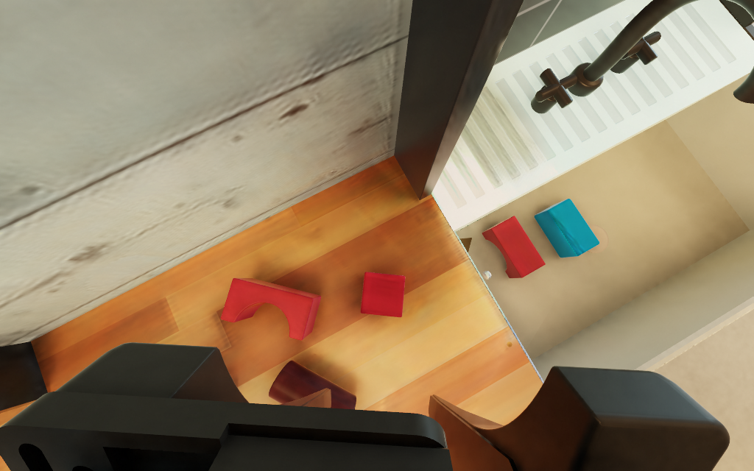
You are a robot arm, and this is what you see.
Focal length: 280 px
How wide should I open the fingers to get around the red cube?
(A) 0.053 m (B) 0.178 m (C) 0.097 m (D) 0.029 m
D
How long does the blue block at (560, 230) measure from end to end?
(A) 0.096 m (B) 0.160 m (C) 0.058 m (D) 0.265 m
C
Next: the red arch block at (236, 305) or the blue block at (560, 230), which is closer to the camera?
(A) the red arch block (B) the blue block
A
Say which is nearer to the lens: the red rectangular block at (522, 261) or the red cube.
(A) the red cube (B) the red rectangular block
A
